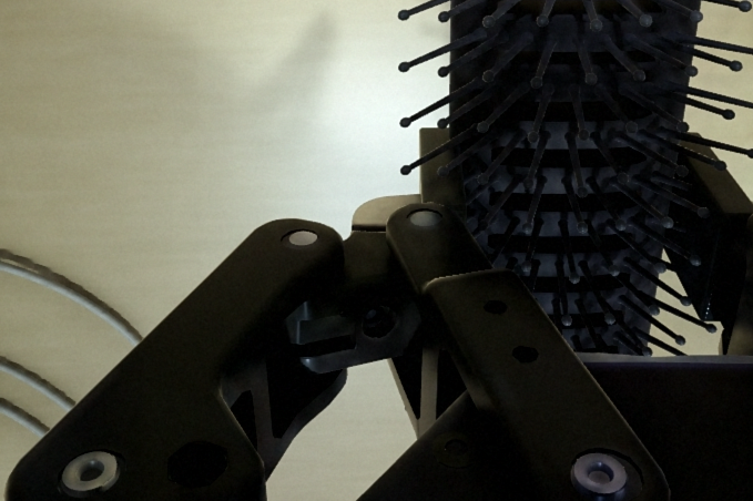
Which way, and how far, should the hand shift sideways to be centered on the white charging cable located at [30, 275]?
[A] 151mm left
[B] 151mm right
A

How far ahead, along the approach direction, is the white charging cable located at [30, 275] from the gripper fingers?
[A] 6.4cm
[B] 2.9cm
A

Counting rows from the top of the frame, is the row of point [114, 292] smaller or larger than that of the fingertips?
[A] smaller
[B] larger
B

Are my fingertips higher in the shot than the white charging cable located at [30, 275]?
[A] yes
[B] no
A

